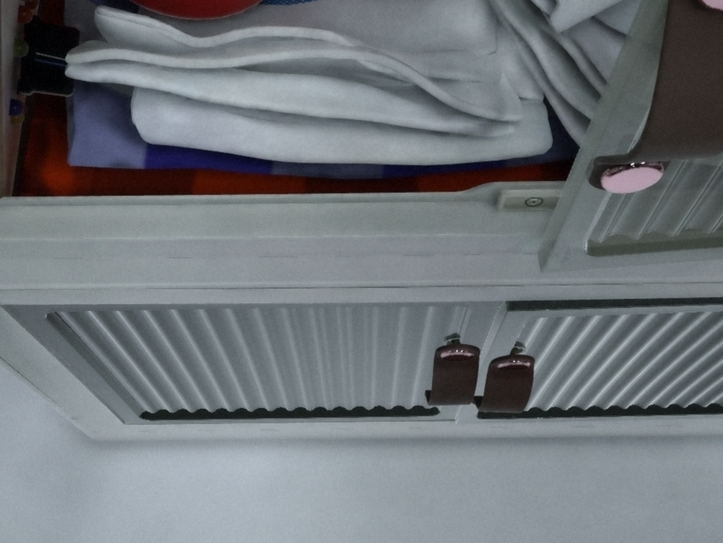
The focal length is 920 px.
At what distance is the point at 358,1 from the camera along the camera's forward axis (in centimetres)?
33.0

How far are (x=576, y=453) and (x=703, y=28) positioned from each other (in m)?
0.447

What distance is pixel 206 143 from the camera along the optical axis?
0.298 metres

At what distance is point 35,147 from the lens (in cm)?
32.0

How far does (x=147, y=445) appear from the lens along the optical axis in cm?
58.9

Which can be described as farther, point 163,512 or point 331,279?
point 163,512

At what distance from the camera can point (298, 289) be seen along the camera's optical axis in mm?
344

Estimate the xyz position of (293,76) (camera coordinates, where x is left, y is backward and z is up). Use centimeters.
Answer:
(2.2, -30.0, 6.3)

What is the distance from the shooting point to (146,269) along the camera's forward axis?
32.4cm

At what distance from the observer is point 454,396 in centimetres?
44.0

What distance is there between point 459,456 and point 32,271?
33.8 cm

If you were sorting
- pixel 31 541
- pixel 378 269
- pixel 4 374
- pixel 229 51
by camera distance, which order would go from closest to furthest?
pixel 229 51, pixel 378 269, pixel 31 541, pixel 4 374

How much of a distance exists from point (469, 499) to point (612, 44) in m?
0.347

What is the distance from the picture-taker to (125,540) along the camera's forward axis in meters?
0.566

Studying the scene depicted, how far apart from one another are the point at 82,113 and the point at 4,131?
0.040 metres

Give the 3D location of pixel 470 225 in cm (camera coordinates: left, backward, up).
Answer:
(-3.6, -30.1, 1.5)

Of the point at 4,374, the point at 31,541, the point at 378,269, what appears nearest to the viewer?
the point at 378,269

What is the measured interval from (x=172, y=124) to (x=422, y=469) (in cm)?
35.2

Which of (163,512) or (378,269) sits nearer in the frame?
(378,269)

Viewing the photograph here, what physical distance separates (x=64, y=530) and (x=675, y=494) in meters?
0.381

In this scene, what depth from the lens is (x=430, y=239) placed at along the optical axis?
0.303m

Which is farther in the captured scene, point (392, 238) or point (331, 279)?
point (331, 279)

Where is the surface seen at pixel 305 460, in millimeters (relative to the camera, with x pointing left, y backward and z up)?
(35, -585, -120)
